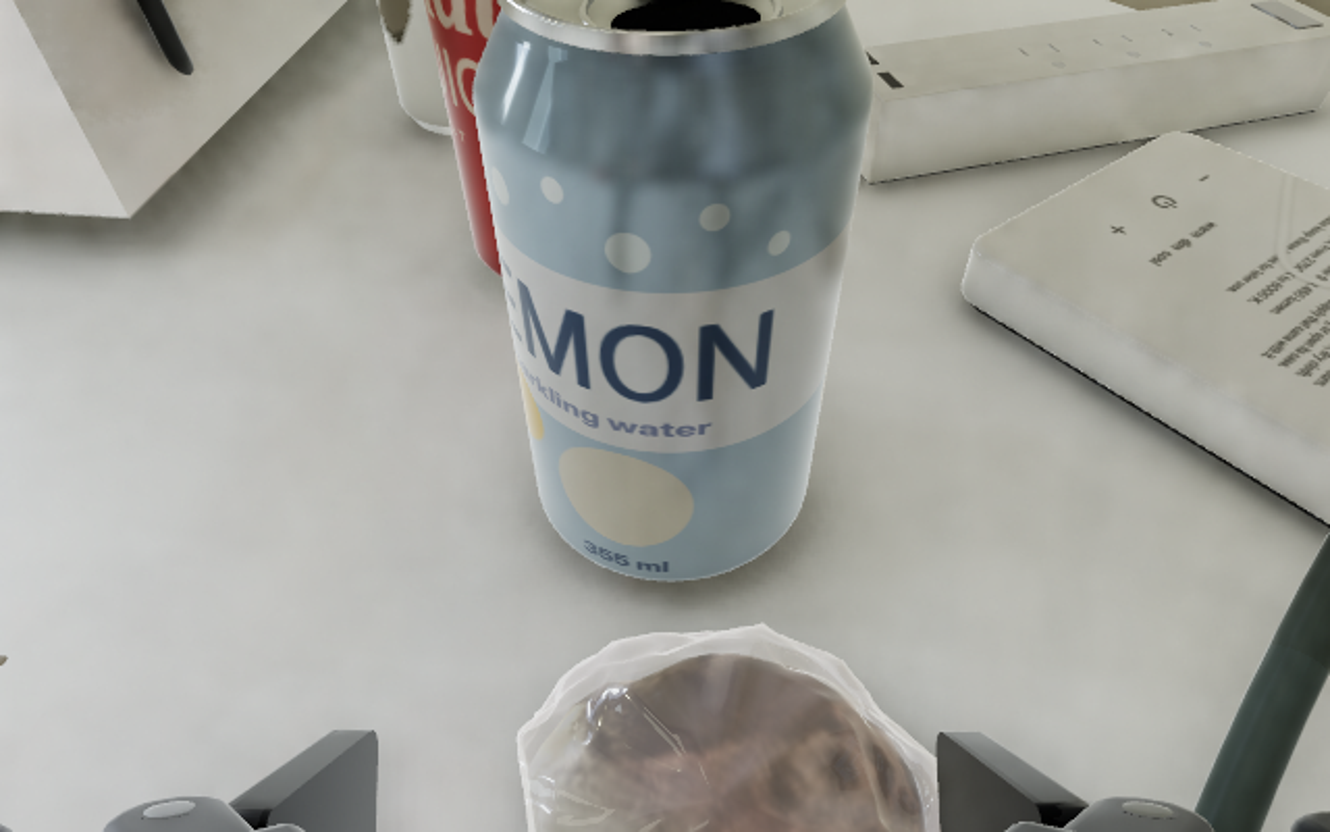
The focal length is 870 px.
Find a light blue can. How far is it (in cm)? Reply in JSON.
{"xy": [655, 144], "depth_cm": 11.9}
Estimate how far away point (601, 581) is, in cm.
20.0
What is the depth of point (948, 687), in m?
0.181
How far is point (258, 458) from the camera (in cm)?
22.8
